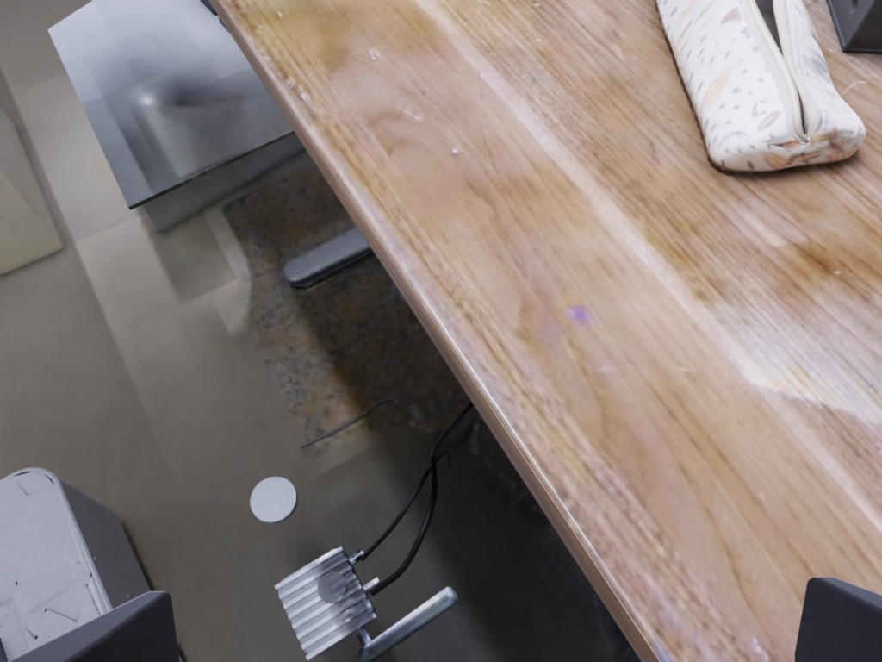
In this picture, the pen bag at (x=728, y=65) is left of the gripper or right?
Right
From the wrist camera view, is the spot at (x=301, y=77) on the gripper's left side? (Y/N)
Y
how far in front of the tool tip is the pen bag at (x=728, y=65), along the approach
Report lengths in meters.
Roughly 0.32 meters
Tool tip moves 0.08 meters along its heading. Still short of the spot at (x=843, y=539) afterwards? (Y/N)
Y
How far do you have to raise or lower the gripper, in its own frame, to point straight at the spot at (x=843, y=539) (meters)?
Down 0.09 meters
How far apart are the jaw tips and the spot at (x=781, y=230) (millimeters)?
Roughly 323 millimeters
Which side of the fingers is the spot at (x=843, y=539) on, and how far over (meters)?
Right 0.16 meters
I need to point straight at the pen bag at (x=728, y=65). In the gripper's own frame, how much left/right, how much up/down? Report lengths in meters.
Right 0.15 meters, then up 0.10 meters
